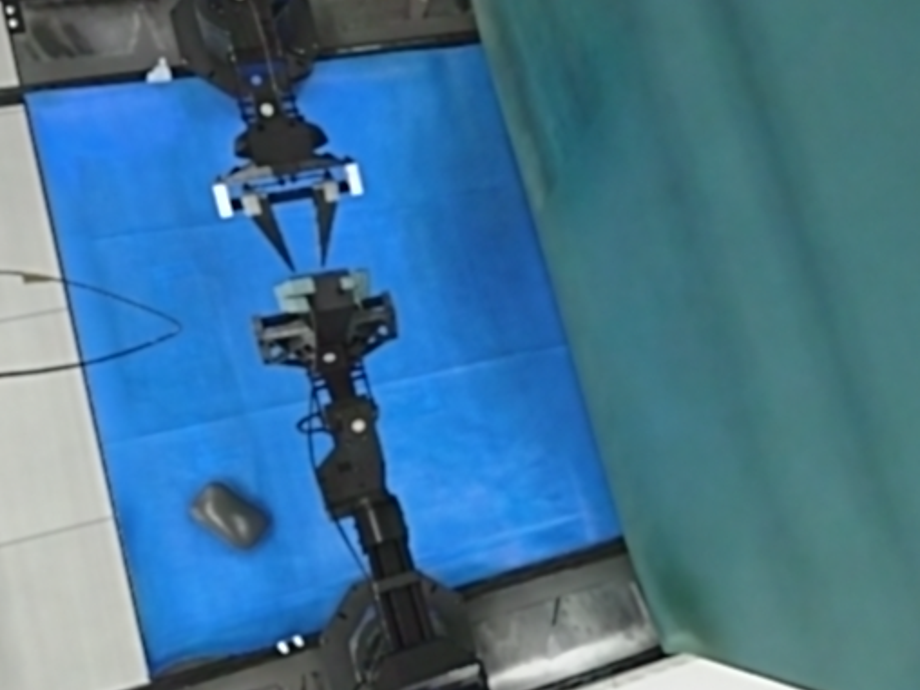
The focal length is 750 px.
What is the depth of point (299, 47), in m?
1.143
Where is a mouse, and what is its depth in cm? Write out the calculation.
Position in the image: (227, 509)
Edges: (198, 492), (260, 537)
Size in pixels = sqrt((260 - 198)^2 + (537 - 492)^2) = 77 px
Real size: about 10.4 cm
Distance from the camera = focal length * real size / size in pixels = 750 * 10.4 / 77 = 101.3 cm
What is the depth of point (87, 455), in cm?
171.5
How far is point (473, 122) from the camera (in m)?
1.233
